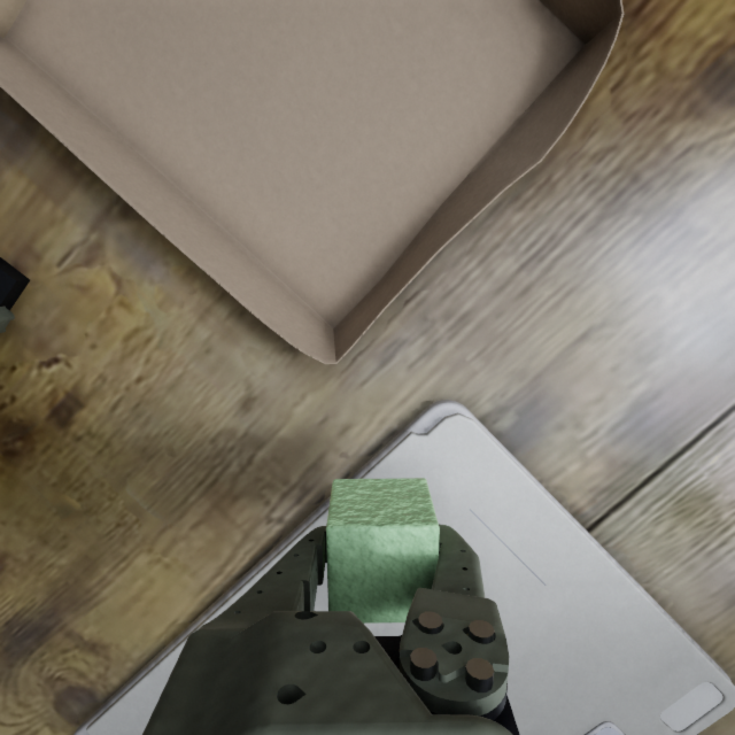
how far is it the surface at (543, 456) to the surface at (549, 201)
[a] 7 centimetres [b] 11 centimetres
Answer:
b
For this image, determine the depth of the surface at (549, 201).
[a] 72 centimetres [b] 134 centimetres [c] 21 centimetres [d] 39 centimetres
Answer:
c
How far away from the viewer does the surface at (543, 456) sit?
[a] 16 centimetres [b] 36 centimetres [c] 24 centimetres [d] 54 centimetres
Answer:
c
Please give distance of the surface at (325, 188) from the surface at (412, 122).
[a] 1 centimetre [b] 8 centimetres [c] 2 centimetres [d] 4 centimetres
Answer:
d
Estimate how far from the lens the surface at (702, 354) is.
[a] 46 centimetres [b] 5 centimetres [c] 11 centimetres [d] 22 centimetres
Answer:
d
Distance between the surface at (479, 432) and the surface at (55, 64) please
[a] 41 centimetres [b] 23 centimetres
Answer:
b
